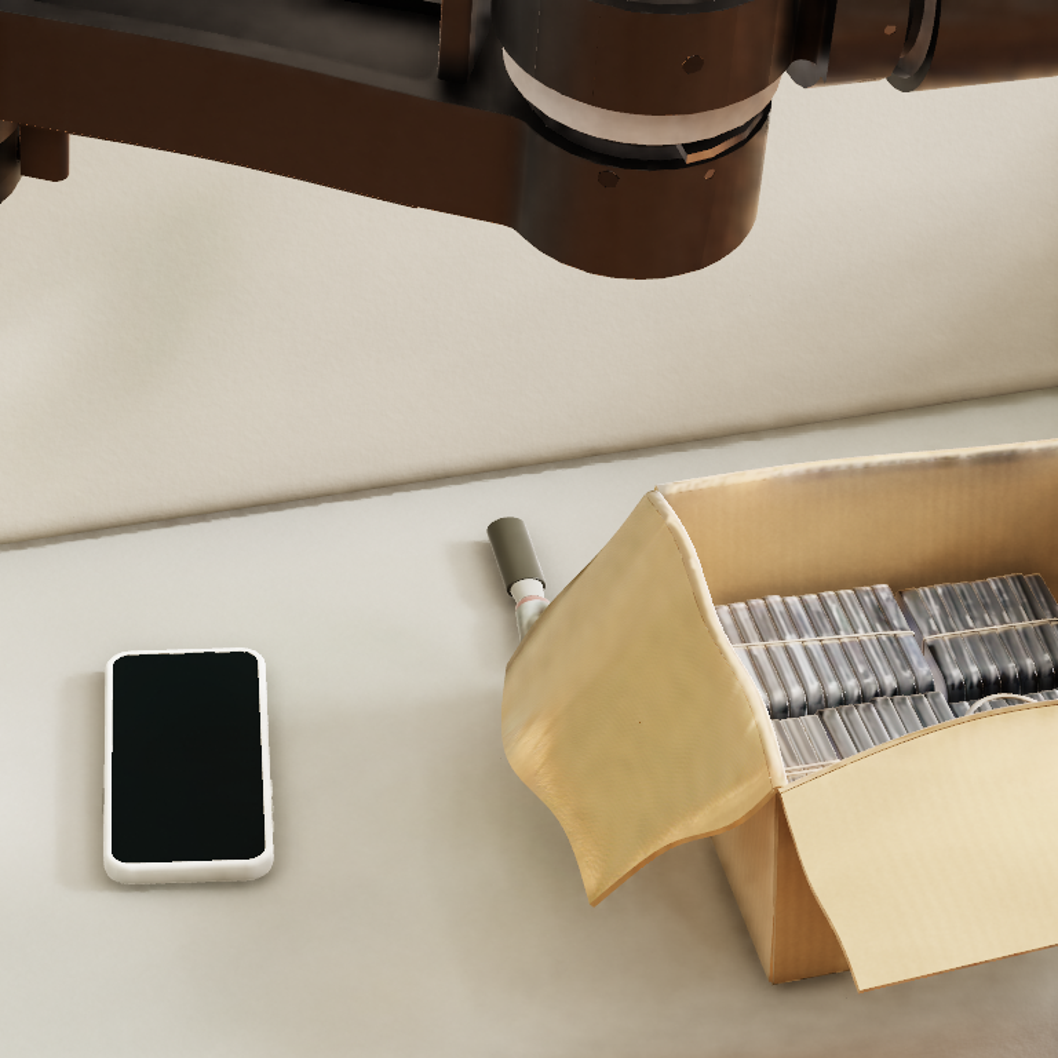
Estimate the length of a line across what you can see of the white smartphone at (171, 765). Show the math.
True size ≈ 7.9 cm
Edge pixels: (104, 768), (269, 763)
Size in the image = √((269 - 104)² + (768 - 763)²) = 165 px
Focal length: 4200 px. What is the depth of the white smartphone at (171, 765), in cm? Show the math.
Distance from the camera = focal length · true size / size in the image = 4200 · 7.9 / 165 = 201.1 cm
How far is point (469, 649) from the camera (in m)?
2.116
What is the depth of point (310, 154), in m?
1.343
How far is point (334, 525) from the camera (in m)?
2.203
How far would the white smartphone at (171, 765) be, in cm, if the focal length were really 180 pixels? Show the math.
Distance from the camera = focal length · true size / size in the image = 180 · 7.9 / 165 = 8.6 cm
